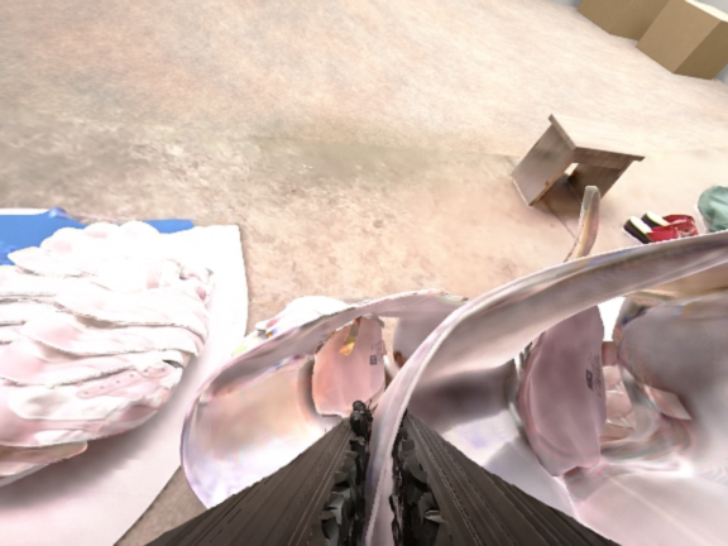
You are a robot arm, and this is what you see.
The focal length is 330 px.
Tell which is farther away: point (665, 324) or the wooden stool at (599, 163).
wooden stool at (599, 163)
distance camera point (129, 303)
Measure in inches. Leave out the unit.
20.3
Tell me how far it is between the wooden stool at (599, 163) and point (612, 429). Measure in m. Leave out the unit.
0.971
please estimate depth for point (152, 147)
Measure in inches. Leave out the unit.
37.1
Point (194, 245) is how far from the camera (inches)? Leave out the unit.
29.7
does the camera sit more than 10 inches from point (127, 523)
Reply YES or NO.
YES
